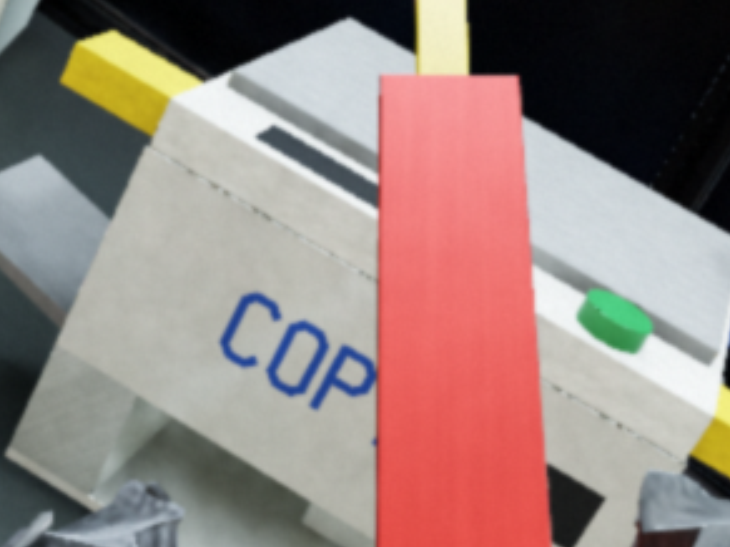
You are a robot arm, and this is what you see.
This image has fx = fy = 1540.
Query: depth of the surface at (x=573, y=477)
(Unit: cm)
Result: Maybe 41.8cm.
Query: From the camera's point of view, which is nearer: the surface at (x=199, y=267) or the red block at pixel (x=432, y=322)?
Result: The red block at pixel (x=432, y=322).
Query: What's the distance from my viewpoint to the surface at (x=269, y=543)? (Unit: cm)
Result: Depth: 48.6cm.
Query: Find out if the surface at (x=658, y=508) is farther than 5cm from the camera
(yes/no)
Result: yes
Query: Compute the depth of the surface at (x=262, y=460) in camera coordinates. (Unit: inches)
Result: Its depth is about 17.5in.
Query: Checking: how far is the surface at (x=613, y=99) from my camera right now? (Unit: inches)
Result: It's 27.5in away.
